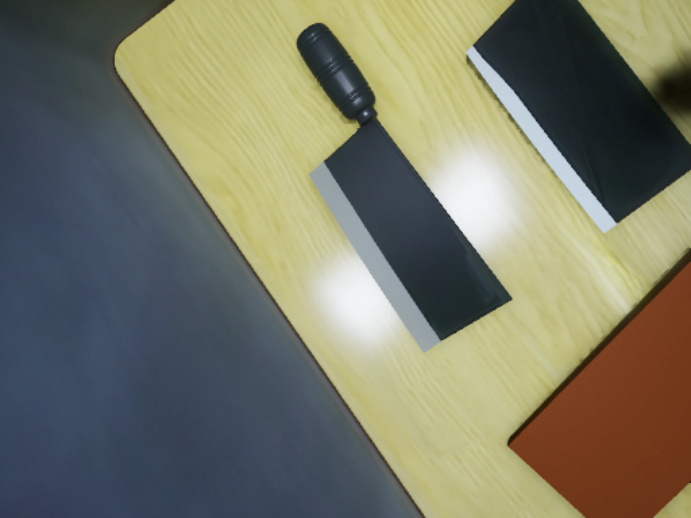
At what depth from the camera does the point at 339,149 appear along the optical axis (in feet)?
1.571

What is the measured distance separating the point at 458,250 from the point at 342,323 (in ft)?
0.373

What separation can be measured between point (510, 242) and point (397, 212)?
0.096 metres

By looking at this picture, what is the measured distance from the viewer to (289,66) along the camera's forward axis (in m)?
0.499

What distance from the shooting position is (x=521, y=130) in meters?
0.481

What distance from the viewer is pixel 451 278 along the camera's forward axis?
0.479m

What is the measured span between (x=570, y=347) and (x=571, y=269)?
2.50 inches

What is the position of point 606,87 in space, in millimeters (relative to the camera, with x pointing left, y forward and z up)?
(-207, 465, 136)

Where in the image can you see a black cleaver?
[379, 193]

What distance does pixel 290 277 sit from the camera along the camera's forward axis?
0.498m

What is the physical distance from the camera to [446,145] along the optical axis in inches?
19.16

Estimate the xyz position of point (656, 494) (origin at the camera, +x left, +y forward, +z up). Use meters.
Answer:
(-0.242, 0.457, -0.183)

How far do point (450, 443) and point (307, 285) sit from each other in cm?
17.7

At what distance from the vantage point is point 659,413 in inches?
17.90

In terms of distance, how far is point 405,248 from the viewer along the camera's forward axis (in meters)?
0.480

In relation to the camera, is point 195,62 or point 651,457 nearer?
point 651,457

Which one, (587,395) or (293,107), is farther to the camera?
(293,107)
